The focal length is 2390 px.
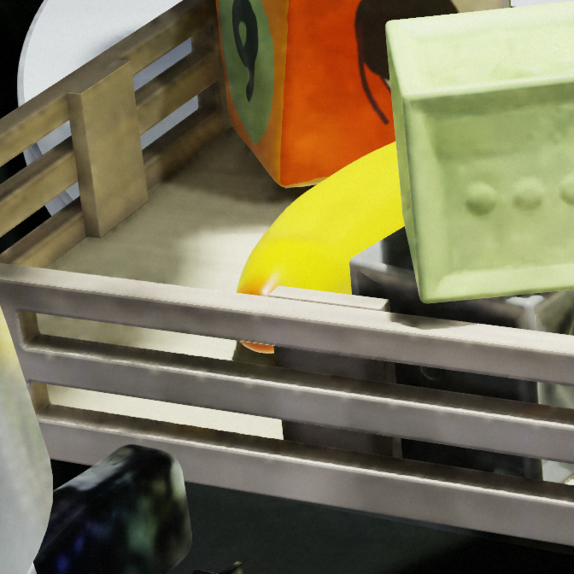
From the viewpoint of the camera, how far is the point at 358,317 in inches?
22.59

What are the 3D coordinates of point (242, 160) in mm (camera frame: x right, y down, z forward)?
(-15, -43, 805)

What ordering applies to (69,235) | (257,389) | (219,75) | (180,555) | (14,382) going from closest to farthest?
(14,382)
(180,555)
(257,389)
(69,235)
(219,75)

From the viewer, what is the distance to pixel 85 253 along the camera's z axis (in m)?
0.745

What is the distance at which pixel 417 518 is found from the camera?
1.923 ft

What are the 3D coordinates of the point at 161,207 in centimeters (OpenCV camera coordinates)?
(-4.1, -2.6, 77.3)

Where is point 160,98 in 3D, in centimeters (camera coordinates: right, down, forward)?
(-4.2, -6.2, 78.9)

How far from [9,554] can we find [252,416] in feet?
1.318

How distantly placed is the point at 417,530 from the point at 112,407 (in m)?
1.439

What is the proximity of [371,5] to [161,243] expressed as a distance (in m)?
0.099

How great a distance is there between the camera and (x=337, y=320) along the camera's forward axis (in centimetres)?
57.3

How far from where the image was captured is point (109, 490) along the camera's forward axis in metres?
0.486

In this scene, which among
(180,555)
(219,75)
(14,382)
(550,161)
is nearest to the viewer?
(14,382)

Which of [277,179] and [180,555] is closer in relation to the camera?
[180,555]

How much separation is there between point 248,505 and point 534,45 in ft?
5.223

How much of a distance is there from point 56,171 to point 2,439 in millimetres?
506

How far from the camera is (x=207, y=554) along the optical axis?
2.055 m

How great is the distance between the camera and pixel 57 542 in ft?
1.551

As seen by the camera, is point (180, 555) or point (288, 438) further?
point (288, 438)

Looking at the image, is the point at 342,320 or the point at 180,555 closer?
the point at 180,555

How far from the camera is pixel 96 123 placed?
0.744 meters

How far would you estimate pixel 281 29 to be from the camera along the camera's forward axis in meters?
0.738

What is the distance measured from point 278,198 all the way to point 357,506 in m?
0.198
